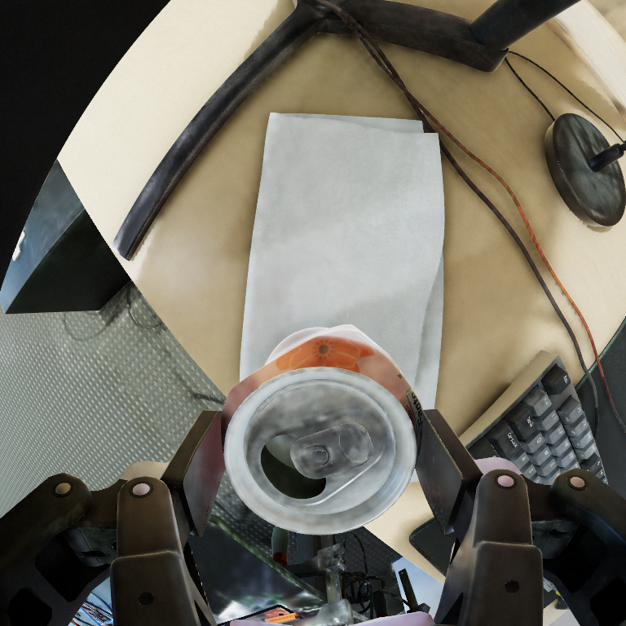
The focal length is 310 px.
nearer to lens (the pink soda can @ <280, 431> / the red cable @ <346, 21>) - The pink soda can
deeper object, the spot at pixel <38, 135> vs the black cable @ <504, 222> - The black cable @ <504, 222>
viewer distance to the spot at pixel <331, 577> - 29.7 cm
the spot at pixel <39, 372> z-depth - 97.1 cm
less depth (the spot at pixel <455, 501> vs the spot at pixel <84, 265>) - The spot at pixel <455, 501>
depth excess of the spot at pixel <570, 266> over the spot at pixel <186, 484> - 15.7 cm
